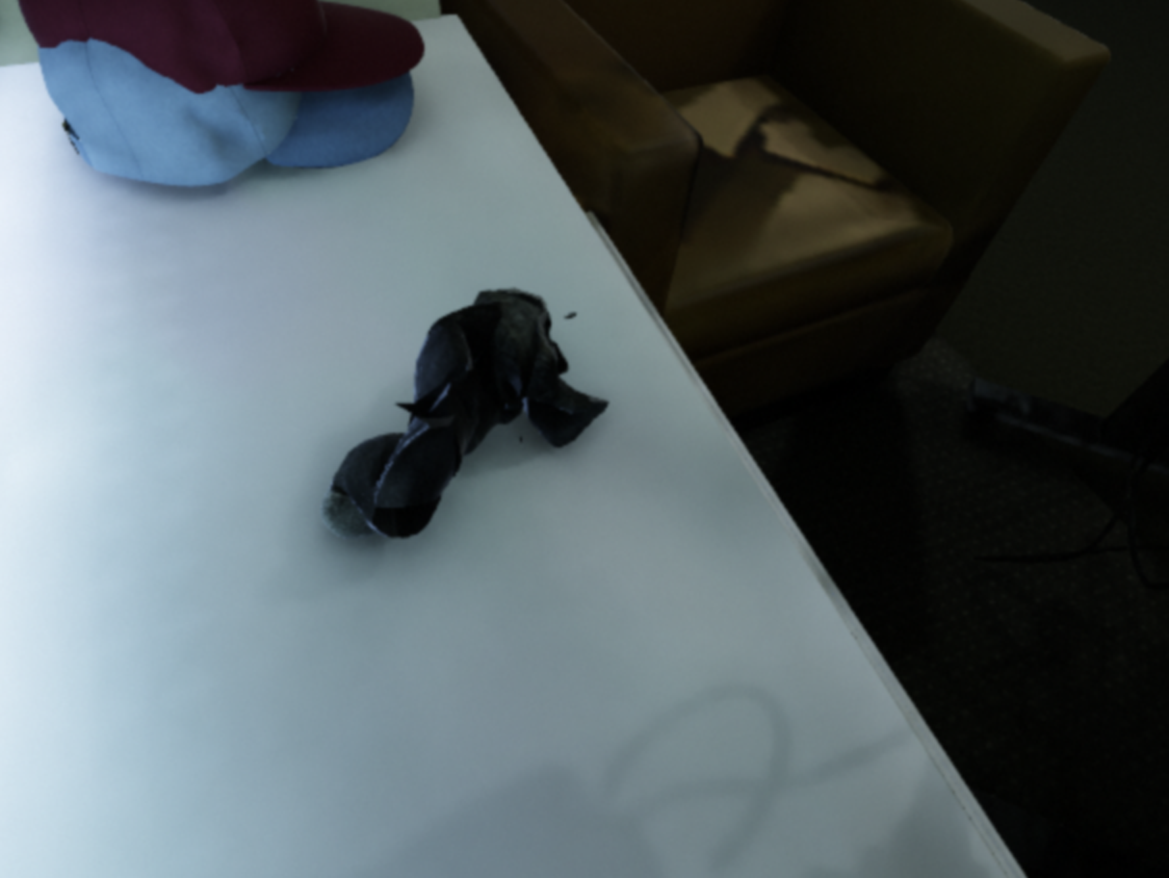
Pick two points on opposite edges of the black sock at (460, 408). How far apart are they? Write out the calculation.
True span ~ 13.1 cm
Edges: (324, 494), (557, 347)
Span in the image = sqrt((557 - 324)**2 + (494 - 347)**2) = 275 px
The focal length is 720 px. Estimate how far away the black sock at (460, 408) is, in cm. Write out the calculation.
Distance from the camera = focal length * true span / span in the image = 720 * 13.1 / 275 = 34.3 cm
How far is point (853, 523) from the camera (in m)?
1.268
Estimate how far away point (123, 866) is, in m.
0.264
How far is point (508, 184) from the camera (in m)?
0.541
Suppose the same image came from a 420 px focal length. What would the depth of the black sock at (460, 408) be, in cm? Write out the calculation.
Distance from the camera = focal length * true span / span in the image = 420 * 13.1 / 275 = 20.0 cm
